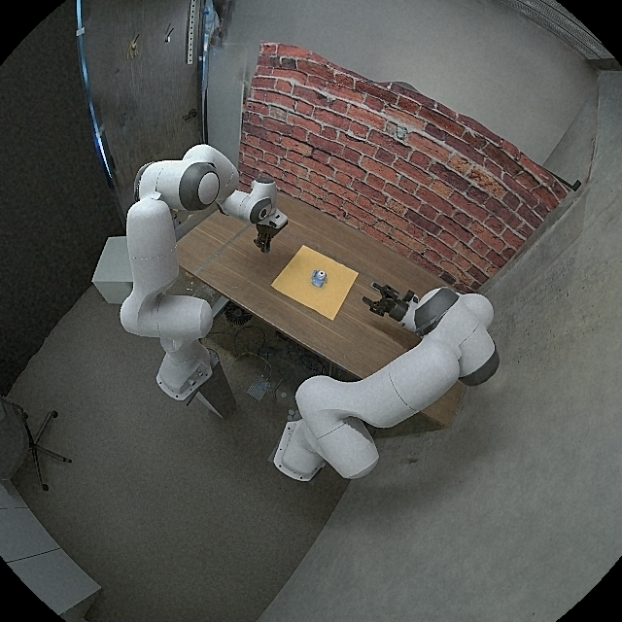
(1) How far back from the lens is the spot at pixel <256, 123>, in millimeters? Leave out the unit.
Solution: 1226
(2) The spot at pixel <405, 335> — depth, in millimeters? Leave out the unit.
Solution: 1144
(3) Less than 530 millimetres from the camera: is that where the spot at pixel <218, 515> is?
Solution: no
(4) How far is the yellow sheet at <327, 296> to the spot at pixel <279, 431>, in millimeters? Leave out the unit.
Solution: 1005
